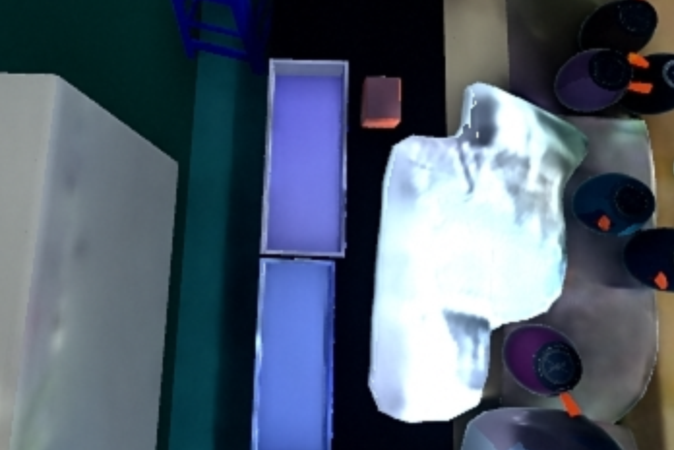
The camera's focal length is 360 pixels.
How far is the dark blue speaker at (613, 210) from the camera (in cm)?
72.0
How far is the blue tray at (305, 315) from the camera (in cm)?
75.8
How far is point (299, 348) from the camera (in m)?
0.781
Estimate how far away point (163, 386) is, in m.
1.625
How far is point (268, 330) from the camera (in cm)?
78.7
